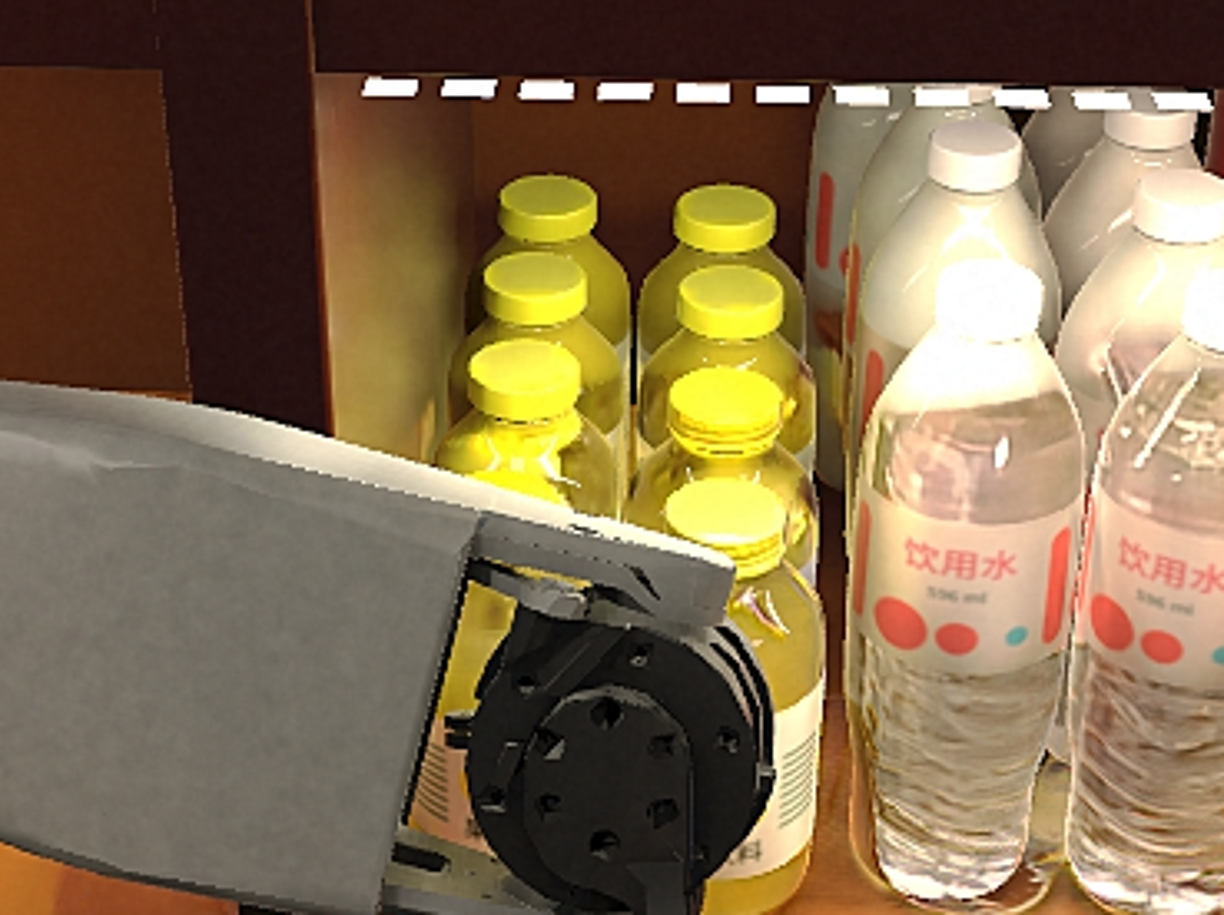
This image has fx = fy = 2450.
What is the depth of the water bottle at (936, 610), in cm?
75.6
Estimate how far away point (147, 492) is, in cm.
49.3
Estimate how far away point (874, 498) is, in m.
0.755
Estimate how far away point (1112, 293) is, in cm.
79.4
